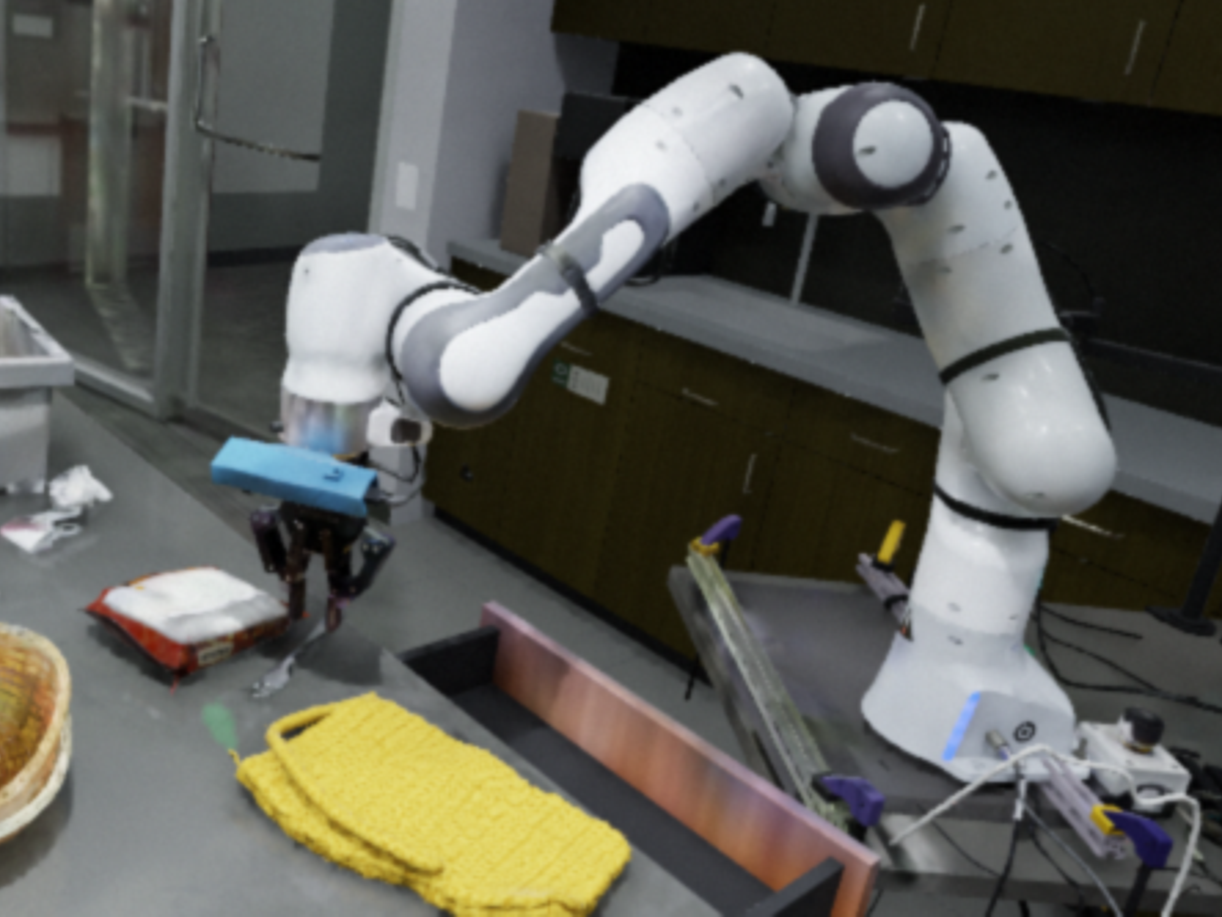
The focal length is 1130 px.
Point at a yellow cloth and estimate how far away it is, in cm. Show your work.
Location: (378, 821)
Edge pixels: (267, 733), (594, 906)
Size in pixels = √((594 - 267)² + (906 - 733)²) = 370 px
Actual size ≈ 28.5 cm
Depth = focal length × actual size / size in pixels = 1130 × 28.5 / 370 = 87.0 cm
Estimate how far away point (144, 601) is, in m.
1.025
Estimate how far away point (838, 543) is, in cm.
249.1
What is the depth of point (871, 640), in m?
1.384
